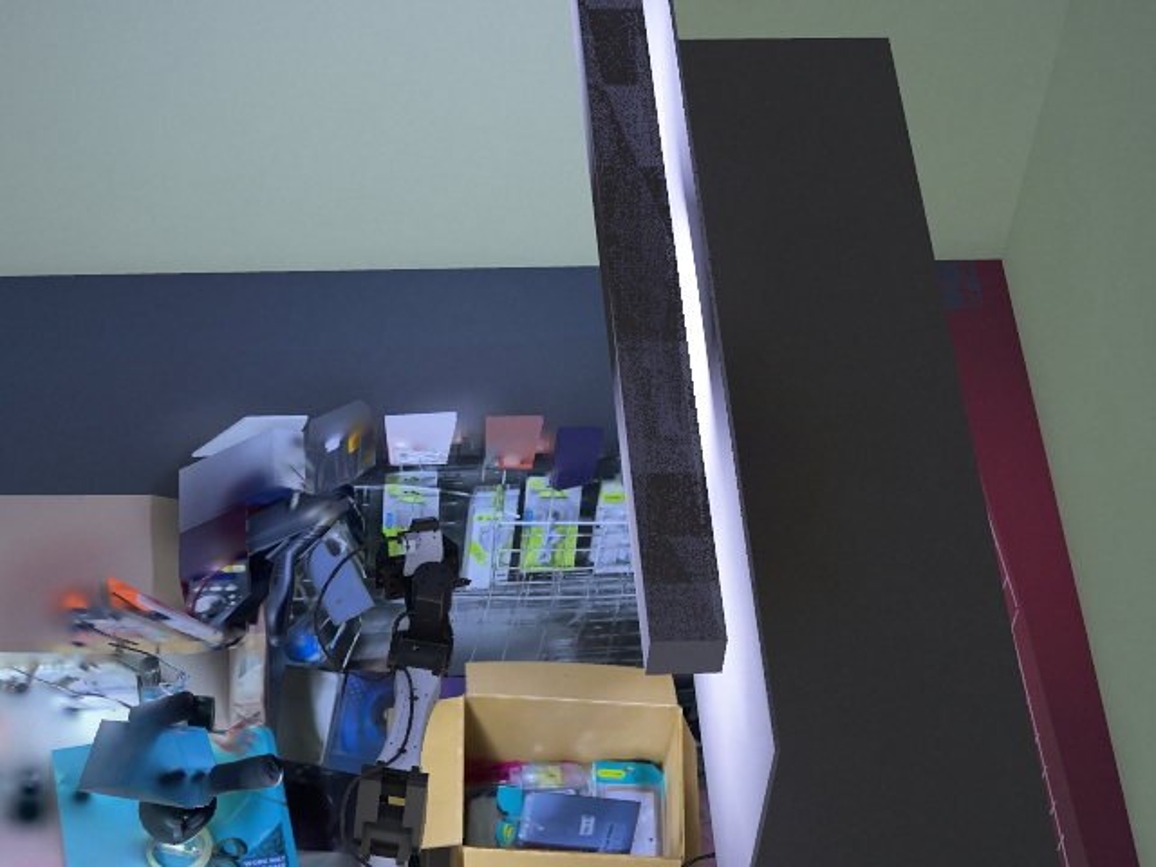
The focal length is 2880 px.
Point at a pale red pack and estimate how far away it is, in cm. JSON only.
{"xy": [508, 443], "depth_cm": 402.6}
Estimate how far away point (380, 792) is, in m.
3.89
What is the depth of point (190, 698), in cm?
383.3
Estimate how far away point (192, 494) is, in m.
3.96
